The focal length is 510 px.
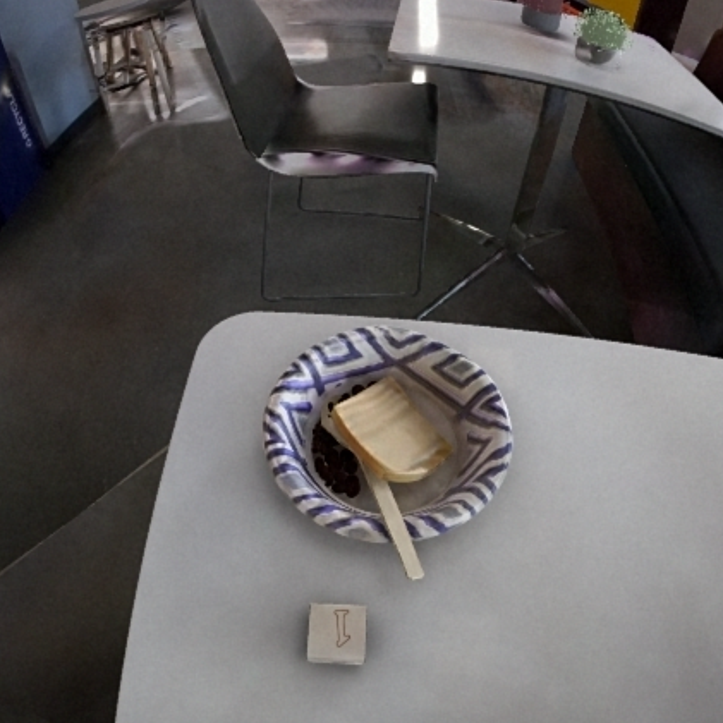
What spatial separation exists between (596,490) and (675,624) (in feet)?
0.360

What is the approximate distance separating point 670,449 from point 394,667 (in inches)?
10.25

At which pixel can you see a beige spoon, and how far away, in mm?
[397, 536], 253 mm

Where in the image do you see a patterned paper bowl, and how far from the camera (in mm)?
(351, 363), 346 mm

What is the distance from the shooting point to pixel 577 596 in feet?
0.888

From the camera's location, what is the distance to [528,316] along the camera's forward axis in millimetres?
1427

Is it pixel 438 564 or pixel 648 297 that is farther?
pixel 648 297

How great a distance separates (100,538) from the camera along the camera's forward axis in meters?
0.362

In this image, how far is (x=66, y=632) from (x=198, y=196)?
1.681 meters

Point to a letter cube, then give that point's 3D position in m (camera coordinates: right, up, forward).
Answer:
[325,643], at (-0.018, -0.141, 0.227)

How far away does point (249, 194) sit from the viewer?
1769mm

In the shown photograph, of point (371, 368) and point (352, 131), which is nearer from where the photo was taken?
point (371, 368)

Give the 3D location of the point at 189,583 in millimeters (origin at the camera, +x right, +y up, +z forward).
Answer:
(-104, -131, 271)

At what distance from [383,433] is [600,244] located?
5.511 ft

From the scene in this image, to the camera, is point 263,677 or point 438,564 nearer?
point 263,677

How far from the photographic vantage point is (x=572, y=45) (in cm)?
93.4

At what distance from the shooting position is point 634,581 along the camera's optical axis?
275 millimetres

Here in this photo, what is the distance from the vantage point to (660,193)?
43.18 inches

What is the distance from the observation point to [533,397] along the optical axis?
359 mm

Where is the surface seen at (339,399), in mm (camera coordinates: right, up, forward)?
(-15, -26, 344)
